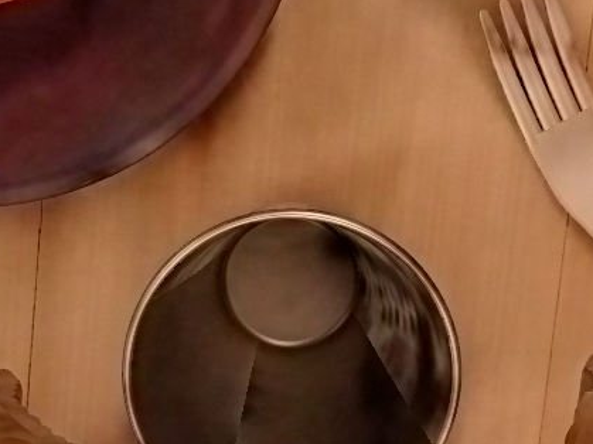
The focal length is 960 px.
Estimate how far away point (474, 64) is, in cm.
27.2
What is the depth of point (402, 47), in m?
0.272
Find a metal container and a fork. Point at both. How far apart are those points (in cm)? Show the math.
Metal container: at (297, 333), depth ≈ 27.6 cm
Fork: at (566, 161), depth ≈ 27.1 cm
Gap across the image ≈ 9.0 cm
Depth gap = 27.6 − 27.1 = 0.5 cm
Total distance = √(gap across the image² + depth gap²) = √(9.0² + 0.5²) = 9.0 cm
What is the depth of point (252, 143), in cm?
27.4
